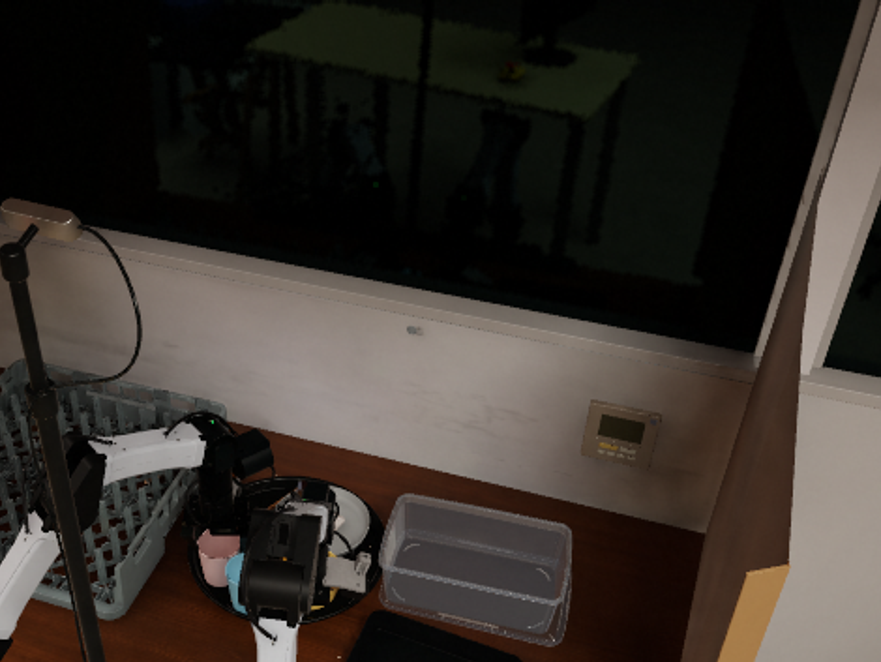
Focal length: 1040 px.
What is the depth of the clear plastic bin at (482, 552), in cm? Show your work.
Actual size ≈ 32.4 cm
Edge pixels: (382, 543), (567, 582)
Size in pixels = sqrt((567 - 382)^2 + (582 - 543)^2) = 189 px
Depth = focal length * actual size / size in pixels = 1040 * 32.4 / 189 = 178.3 cm
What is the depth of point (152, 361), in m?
2.188
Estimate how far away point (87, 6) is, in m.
1.833
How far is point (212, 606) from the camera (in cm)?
180.4
